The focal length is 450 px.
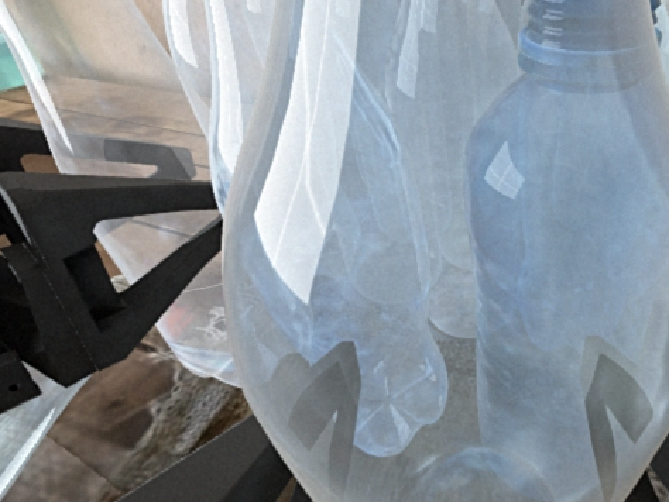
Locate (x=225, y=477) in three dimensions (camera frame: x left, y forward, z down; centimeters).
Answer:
(1.1, 6.6, 2.9)

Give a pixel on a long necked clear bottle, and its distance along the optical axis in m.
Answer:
[82,81], 0.181 m

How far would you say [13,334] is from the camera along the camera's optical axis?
0.650 feet

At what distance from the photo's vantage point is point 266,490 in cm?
7.0

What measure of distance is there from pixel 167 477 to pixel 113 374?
281 mm

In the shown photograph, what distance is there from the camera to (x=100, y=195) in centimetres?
17.1

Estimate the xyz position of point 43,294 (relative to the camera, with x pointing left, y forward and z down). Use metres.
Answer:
(0.075, 0.169, 0.013)

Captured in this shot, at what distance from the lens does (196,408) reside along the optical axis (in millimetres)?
287

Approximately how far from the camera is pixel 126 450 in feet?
0.924

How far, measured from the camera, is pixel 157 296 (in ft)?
0.645

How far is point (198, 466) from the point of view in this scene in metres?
0.070

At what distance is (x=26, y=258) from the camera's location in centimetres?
17.0
